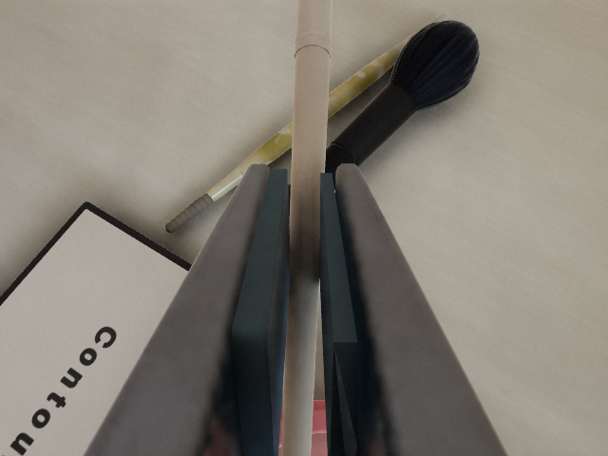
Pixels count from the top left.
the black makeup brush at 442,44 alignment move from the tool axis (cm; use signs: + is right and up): 4.6, 2.5
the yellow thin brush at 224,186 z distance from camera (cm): 14.8
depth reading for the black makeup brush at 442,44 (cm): 14.4
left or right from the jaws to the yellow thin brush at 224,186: left
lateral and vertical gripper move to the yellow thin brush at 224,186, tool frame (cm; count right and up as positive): -2.8, -2.0
